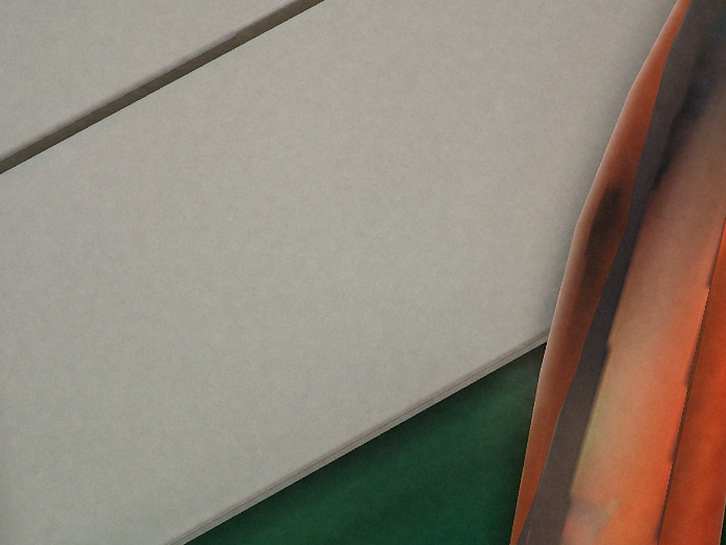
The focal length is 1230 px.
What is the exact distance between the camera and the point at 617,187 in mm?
99

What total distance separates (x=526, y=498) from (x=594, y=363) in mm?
12

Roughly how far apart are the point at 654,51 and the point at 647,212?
0.02 metres

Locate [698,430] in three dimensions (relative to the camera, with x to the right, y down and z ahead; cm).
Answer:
(2.5, 1.2, 9.3)

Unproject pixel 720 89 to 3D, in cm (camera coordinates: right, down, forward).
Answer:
(2.8, -1.4, 9.6)

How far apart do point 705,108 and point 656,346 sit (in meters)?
0.02

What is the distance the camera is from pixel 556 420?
9.6cm

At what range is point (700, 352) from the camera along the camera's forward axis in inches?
3.68

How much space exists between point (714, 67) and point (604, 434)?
30mm

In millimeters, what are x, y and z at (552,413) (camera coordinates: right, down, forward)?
(15, 11, 96)

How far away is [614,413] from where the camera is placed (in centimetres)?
9.2

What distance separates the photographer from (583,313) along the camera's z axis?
0.10 m

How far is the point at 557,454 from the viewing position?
94 mm

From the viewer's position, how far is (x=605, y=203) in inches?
3.90

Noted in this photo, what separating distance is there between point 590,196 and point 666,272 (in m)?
0.01

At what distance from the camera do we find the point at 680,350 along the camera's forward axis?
0.09m

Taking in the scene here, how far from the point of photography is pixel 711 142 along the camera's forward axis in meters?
0.10
